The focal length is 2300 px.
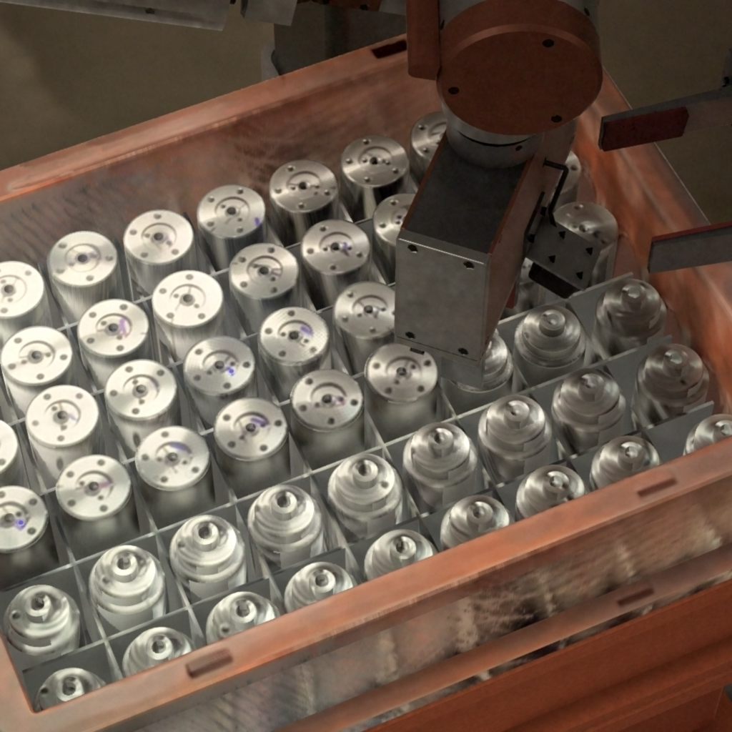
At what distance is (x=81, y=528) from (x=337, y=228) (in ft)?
0.741

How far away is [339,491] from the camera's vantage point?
118.1 cm

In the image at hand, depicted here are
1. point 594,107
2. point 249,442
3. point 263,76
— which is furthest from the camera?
point 263,76

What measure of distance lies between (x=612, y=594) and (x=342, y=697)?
6.17 inches

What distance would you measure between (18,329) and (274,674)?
26.8 cm

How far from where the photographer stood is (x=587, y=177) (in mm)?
1312

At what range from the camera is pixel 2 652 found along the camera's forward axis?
3.542 feet

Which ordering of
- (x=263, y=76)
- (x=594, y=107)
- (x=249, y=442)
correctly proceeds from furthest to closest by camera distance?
(x=263, y=76) → (x=594, y=107) → (x=249, y=442)

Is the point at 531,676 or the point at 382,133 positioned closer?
the point at 531,676

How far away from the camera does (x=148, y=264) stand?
1.254m

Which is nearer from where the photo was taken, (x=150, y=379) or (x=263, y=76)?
(x=150, y=379)

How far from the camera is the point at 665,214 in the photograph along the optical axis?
1227 millimetres

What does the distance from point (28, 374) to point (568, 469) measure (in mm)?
288

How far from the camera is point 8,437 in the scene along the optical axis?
46.86 inches

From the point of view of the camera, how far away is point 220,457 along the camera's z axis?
1197mm

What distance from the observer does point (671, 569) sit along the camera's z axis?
1231 millimetres

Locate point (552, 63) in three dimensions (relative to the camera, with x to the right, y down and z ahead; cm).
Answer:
(7.2, -11.7, 89.3)

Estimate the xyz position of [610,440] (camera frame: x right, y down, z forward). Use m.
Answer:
(0.128, 0.039, 1.198)

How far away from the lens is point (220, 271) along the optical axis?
128.0 centimetres

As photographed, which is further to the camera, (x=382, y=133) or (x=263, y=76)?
(x=263, y=76)

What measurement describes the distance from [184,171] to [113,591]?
0.259 meters

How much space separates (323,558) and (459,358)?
0.487 ft

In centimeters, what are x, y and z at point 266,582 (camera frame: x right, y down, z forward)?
(-5.1, 11.1, 117.3)
